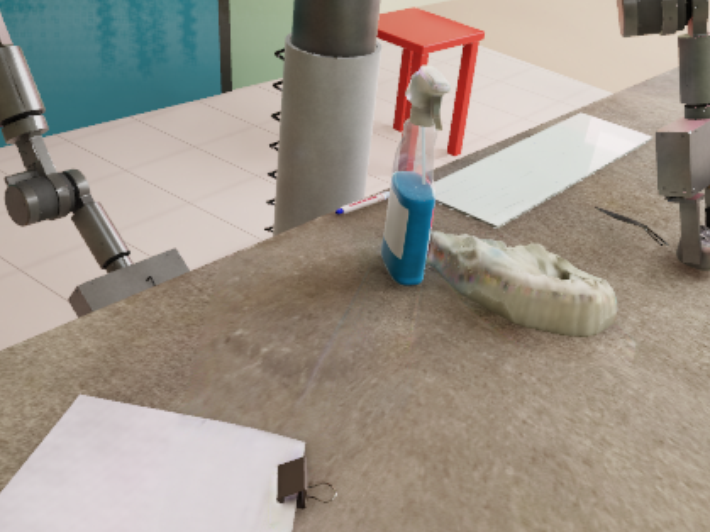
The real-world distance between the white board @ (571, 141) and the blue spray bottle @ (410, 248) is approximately 60.2 cm.
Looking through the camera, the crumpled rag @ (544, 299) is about 115.0 cm away.
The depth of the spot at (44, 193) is 131.8 cm.
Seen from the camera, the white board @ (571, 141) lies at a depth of 167.1 cm.
